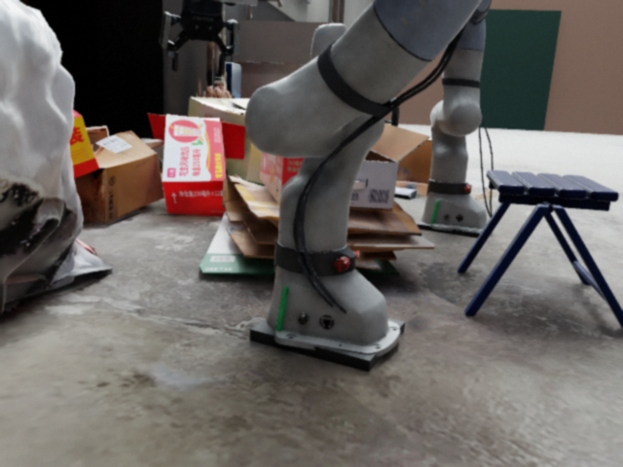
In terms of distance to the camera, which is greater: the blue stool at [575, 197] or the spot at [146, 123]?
The spot at [146, 123]

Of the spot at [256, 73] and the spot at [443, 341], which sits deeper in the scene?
The spot at [256, 73]

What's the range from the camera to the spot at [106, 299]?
Around 0.99 m

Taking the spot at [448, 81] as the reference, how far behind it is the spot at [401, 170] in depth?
Around 0.82 m

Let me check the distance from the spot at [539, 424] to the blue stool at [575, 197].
Around 0.45 m

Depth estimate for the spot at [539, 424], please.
Around 0.68 m

